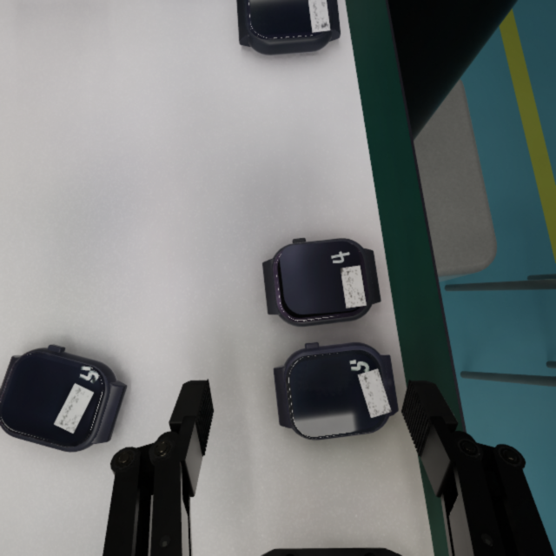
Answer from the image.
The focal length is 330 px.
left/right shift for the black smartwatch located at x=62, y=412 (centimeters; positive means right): -10.8
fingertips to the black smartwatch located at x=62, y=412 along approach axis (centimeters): 1.4
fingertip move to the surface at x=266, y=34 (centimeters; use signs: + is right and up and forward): [-1.7, +12.4, +13.0]
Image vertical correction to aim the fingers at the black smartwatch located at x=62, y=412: down
